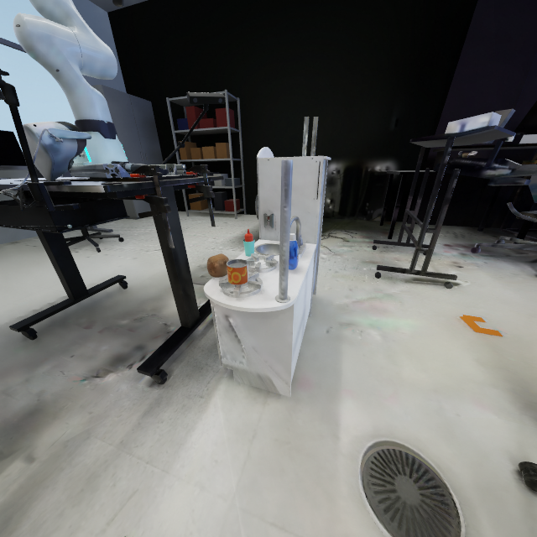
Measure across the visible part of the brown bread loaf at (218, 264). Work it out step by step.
True span ≈ 8.0 cm
Edges: (218, 254), (218, 277)
Apparent span = 277 - 254 = 23 px
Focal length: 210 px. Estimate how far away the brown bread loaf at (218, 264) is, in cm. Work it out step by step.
Distance = focal length × true span / apparent span = 210 × 8.0 / 23 = 73.0 cm
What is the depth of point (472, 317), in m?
1.216
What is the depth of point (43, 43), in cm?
60.8
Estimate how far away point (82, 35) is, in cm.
67.2
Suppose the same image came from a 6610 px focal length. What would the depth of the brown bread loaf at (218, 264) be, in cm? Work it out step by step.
Distance = focal length × true span / apparent span = 6610 × 8.0 / 23 = 2299.1 cm
